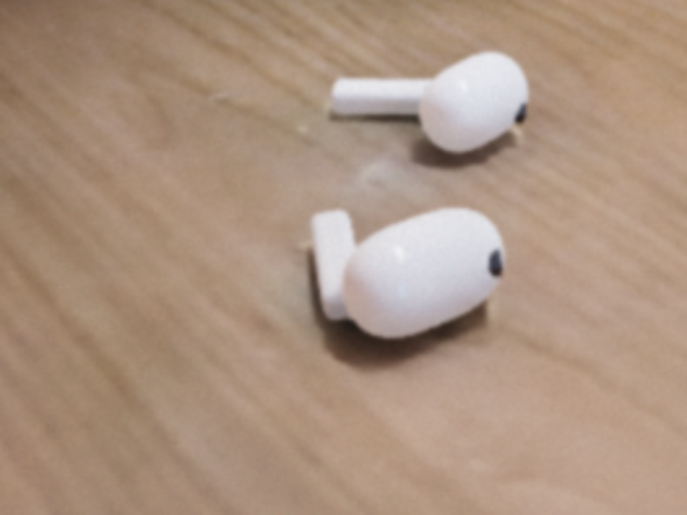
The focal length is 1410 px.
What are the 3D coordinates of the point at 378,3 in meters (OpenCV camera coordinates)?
(0.008, -0.056, 0.316)

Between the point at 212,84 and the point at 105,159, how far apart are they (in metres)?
0.035

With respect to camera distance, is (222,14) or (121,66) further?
(222,14)

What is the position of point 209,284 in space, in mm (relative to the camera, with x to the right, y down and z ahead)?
(-20, 4, 219)

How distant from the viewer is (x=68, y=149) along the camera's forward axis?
0.850 ft

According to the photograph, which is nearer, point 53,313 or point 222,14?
point 53,313

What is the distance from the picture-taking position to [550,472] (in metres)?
0.178

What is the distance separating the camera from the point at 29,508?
0.578ft

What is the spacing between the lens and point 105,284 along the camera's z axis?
22.0 centimetres

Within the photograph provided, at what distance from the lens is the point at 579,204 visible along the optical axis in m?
0.237

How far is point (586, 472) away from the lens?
178 mm

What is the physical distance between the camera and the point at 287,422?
18.9 centimetres

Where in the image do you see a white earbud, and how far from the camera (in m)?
(454, 274), 0.197 m

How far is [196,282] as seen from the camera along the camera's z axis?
0.219 meters

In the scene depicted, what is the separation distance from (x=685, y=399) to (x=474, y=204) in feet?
0.200

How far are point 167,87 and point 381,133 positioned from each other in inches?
1.84

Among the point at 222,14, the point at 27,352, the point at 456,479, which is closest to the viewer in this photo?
the point at 456,479

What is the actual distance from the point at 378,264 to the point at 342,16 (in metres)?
0.128
